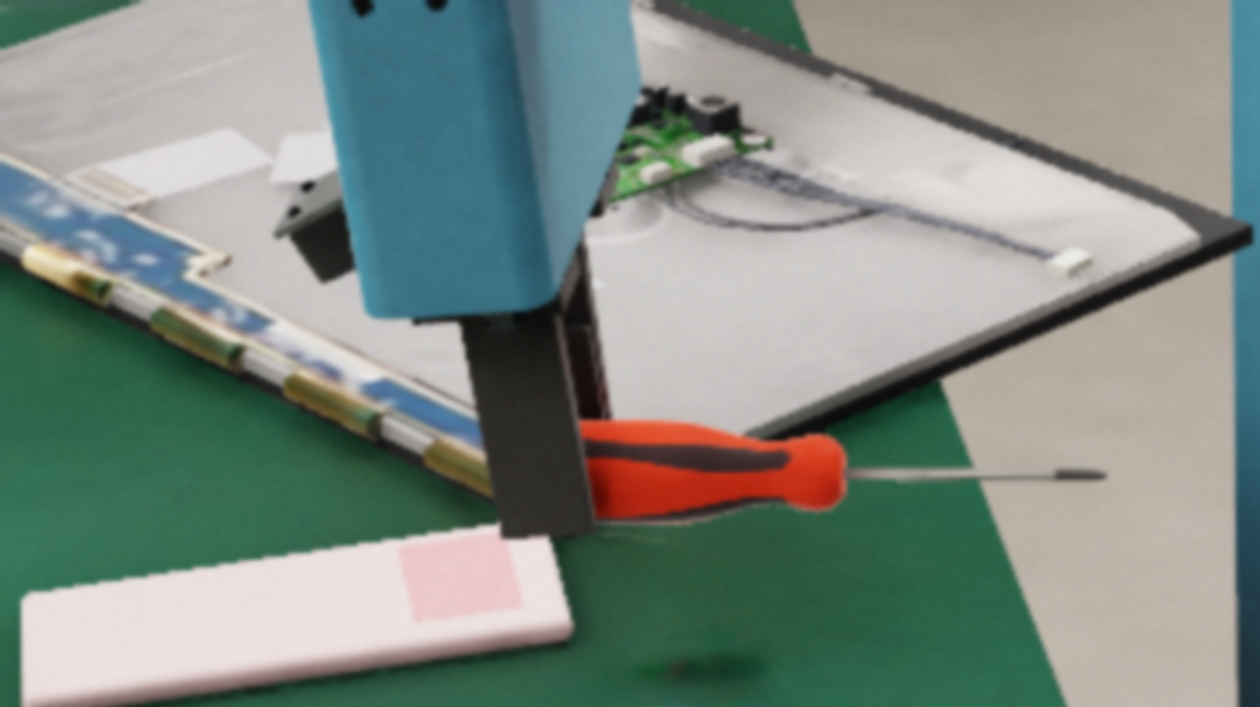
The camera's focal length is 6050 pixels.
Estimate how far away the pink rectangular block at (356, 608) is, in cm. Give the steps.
Real size ≈ 15.0 cm
Edges: (21, 658), (559, 578)
Size in pixels = √((559 - 21)² + (658 - 578)²) = 544 px
Depth = focal length × real size / size in pixels = 6050 × 15.0 / 544 = 166.8 cm
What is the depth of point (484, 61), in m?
1.38
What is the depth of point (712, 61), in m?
2.01
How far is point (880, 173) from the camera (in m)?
1.92
